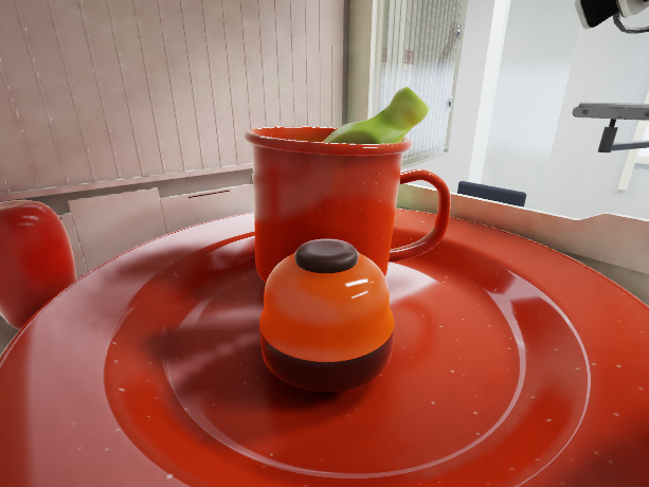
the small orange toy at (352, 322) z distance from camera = 11.2 centimetres
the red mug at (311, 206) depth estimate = 15.7 centimetres
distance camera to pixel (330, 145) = 14.3 centimetres
